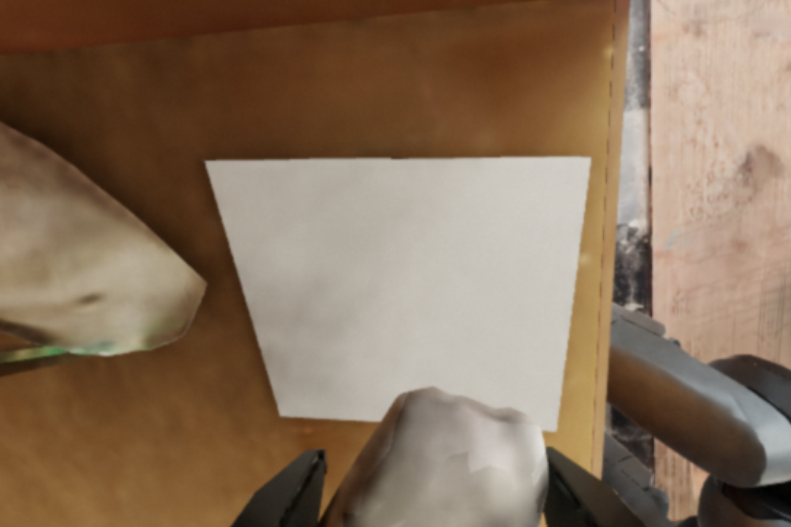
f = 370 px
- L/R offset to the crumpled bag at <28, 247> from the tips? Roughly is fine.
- 0.11 m left, more or less.
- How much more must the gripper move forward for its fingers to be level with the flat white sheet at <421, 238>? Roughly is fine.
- The flat white sheet at <421, 238>: 0.07 m.
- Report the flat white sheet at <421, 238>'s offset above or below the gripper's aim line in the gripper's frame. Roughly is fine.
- It's 0.03 m up.
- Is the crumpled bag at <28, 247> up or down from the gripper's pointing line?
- Move up.
